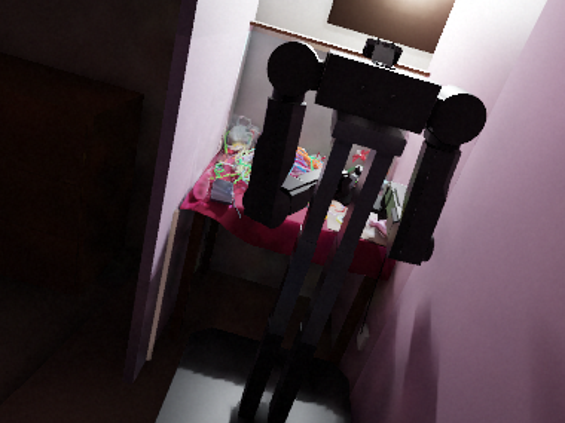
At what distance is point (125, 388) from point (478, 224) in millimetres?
1334

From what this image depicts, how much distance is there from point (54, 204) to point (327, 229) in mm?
1100

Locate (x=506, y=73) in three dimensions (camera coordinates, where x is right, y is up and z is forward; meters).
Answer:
(0.577, 0.358, 1.100)

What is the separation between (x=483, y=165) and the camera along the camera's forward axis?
107.8 cm

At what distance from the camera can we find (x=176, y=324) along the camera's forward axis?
1783 mm

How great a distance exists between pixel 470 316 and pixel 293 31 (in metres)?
1.36

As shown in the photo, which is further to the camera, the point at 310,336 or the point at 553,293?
the point at 310,336

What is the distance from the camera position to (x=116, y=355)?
167.0 centimetres

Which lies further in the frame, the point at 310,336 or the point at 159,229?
the point at 159,229

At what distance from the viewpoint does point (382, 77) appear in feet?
3.07

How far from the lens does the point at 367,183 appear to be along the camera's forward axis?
3.124 ft

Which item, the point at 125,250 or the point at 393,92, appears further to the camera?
the point at 125,250

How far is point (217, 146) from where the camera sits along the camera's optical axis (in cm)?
182.6

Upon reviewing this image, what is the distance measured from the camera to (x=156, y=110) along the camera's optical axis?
1982 millimetres

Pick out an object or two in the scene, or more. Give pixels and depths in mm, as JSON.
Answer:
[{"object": "plastic bag", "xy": [244, 138], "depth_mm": 1879}]

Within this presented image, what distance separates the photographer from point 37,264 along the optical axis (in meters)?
1.81

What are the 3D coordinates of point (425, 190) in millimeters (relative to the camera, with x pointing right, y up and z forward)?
(355, 52, 1056)

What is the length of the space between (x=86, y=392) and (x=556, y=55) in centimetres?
171.8
